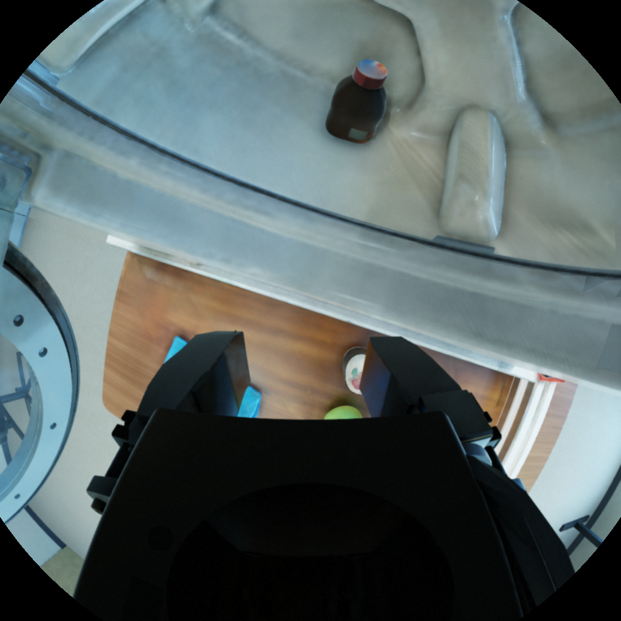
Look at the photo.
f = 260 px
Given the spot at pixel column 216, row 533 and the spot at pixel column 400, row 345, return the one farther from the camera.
the spot at pixel column 400, row 345
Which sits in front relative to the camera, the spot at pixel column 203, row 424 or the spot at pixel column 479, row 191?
the spot at pixel column 203, row 424
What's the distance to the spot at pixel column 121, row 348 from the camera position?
23.5 centimetres
